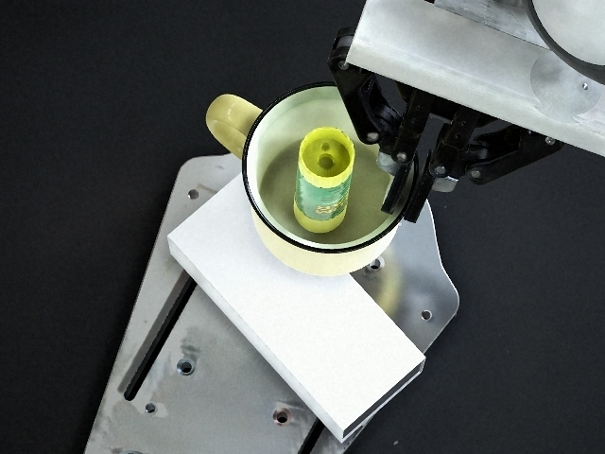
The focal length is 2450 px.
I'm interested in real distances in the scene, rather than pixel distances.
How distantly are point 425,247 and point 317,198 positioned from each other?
16.6cm

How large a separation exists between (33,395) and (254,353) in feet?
0.45

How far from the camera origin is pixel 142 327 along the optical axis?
1.46 metres

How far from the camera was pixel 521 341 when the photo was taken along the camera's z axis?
4.847ft

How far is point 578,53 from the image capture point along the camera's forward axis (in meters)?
1.04

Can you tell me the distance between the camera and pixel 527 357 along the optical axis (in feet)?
4.84

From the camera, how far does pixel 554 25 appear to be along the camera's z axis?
1036 millimetres

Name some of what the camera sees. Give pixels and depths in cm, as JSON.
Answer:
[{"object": "glue stick", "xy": [319, 199], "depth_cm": 132.2}]

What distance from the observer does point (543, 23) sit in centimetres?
104.2

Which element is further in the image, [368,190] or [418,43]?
[368,190]

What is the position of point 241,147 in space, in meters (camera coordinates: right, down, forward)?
(-0.035, -0.045, 1.389)

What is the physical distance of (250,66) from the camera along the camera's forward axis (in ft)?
4.98

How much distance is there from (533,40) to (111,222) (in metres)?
0.42

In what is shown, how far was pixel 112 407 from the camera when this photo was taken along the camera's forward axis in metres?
1.45

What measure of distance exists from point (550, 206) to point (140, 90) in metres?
0.26

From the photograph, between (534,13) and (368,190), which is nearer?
(534,13)

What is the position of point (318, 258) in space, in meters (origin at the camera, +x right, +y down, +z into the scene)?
(0.009, 0.017, 1.341)
